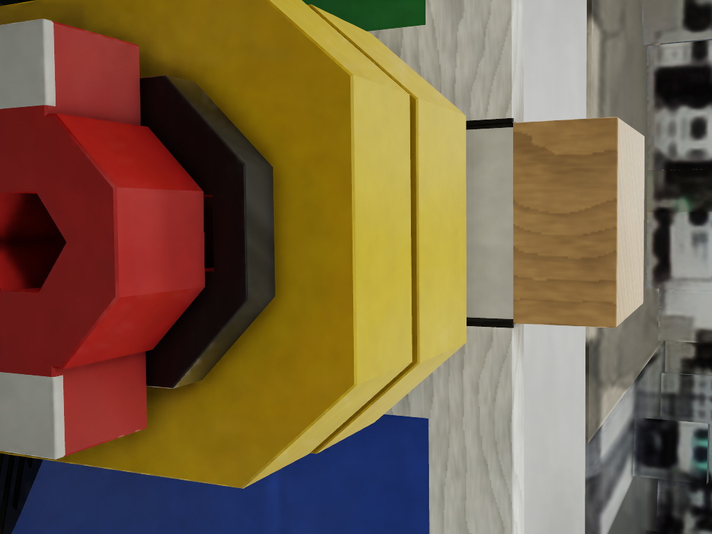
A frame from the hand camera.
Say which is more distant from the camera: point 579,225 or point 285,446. point 579,225
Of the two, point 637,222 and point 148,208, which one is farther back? point 637,222
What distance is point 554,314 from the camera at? approximately 0.183 m
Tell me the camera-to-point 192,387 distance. approximately 0.121 m
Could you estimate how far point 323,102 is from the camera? approximately 0.110 m
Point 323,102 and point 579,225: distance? approximately 0.087 m
